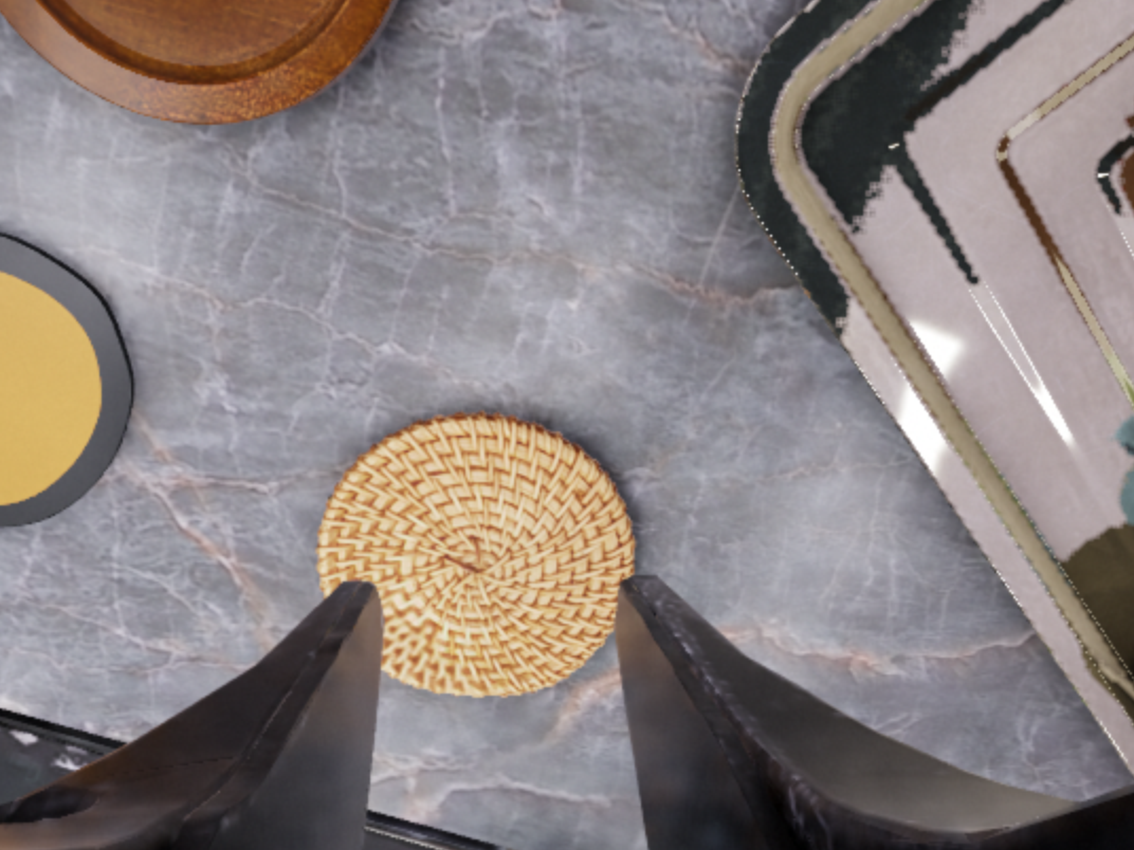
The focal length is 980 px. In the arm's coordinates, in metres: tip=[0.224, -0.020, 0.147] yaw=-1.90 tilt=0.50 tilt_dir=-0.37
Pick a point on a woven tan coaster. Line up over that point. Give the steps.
Woven tan coaster: at (494, 544)
Going straight down, the gripper lands at: (483, 322)
Gap right in the picture ≈ 0.002 m
Gap up in the picture ≈ -0.068 m
Picture right, in the arm's axes = (cos(yaw), sin(yaw)) = (cos(-1.90), sin(-1.90)) = (-0.323, -0.946)
Picture up, in the arm's axes = (-sin(yaw), cos(yaw)) = (0.946, -0.323)
Move = gap right * picture right + gap up * picture up = 0.002 * (-0.323, -0.946) + (-0.068) * (0.946, -0.323) = (-0.065, 0.020) m
Target = tip + move = (0.224, -0.020) + (-0.065, 0.020) = (0.159, 0.000) m
Distance to move = sqrt((-0.065)^2 + 0.020^2) = 0.068 m
Lined up before moving (within 0.02 m)? 0.068 >= 0.02, so no
